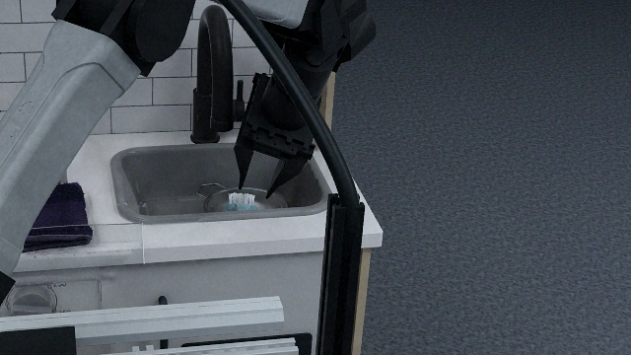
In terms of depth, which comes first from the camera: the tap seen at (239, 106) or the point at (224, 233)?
The point at (224, 233)

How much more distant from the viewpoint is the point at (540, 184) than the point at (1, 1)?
1.47 meters

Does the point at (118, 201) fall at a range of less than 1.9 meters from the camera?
Yes

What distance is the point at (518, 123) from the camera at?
3.05 meters

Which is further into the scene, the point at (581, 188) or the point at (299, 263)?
The point at (581, 188)

